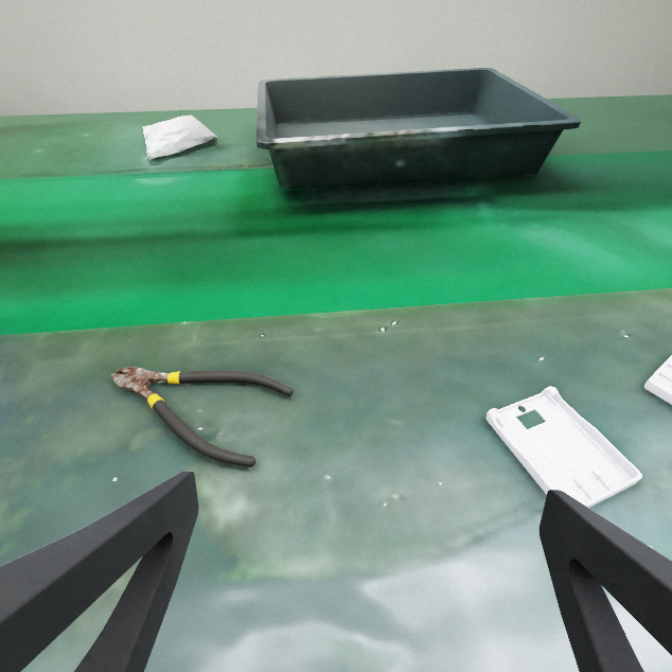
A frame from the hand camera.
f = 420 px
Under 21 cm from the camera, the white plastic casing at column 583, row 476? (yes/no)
No
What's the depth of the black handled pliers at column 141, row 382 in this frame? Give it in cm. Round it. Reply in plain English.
The z-distance from the camera to the black handled pliers at column 141, row 382 is 36 cm.
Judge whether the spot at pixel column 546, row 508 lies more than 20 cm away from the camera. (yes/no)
No
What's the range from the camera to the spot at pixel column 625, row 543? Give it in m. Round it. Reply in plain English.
The spot at pixel column 625, row 543 sits 0.08 m from the camera.
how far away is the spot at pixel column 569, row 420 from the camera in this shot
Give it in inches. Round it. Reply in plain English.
The spot at pixel column 569, row 420 lies at roughly 13 in from the camera.
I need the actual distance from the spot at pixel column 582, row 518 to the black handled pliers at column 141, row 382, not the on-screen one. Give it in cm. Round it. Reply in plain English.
distance from the spot at pixel column 582, row 518 to the black handled pliers at column 141, row 382 is roughly 34 cm
